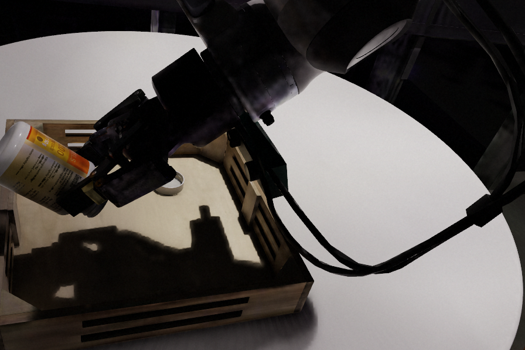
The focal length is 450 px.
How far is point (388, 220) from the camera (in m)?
0.627
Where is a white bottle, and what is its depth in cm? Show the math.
Pixel: (31, 168)
Opposite edges: (23, 196), (55, 140)
Span in pixels = √((55 - 23)² + (196 - 140)²) = 64 px
Real span ≈ 5.4 cm
Depth = focal length × real span / span in pixels = 450 × 5.4 / 64 = 38.0 cm
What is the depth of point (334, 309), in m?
0.482
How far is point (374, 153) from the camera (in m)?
0.768
